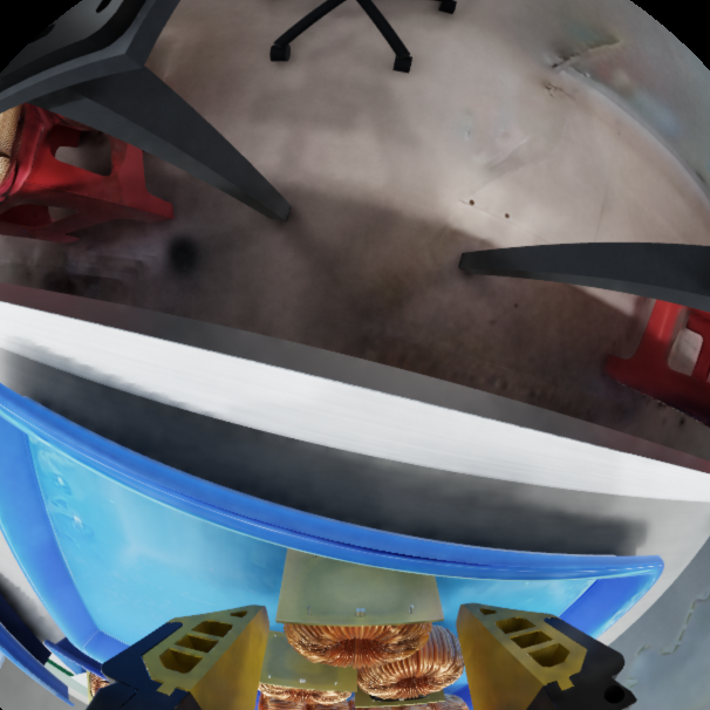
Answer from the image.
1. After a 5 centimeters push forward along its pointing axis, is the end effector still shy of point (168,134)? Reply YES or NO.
YES.
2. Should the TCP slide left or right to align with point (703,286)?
right
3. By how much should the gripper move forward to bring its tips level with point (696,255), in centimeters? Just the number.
6.2
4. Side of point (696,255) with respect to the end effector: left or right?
right
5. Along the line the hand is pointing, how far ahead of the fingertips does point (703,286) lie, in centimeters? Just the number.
5.5
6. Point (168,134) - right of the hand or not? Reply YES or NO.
NO.
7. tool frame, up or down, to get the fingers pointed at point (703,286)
up
